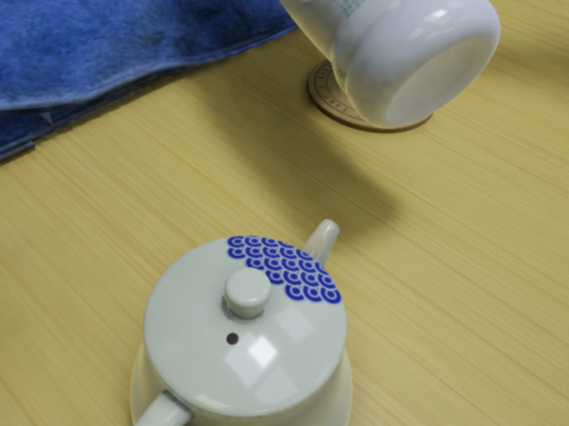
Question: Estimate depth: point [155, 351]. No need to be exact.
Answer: 0.14 metres

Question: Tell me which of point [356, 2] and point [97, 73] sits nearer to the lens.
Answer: point [356, 2]

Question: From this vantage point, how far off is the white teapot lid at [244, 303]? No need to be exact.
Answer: 0.13 metres

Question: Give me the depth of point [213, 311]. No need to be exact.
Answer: 0.14 metres

